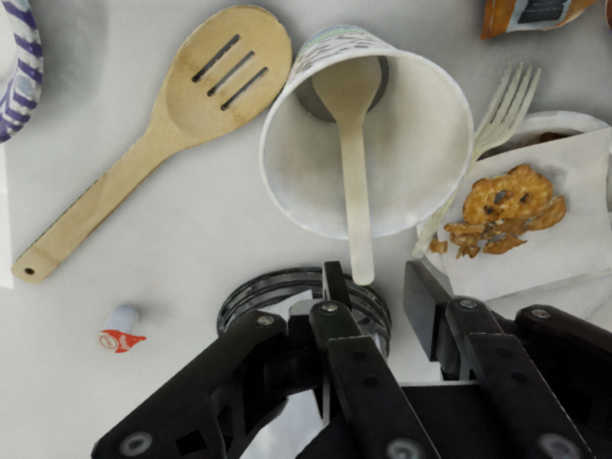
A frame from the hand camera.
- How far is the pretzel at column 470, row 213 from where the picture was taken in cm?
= 31.2
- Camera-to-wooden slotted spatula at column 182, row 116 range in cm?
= 27.6
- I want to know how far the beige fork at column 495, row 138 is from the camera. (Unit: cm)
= 26.6
